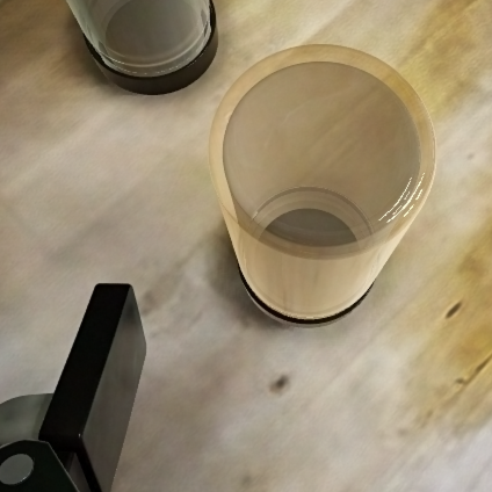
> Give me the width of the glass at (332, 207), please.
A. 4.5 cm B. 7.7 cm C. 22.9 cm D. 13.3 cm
A.
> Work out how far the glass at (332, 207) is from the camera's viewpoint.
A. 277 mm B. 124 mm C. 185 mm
B.
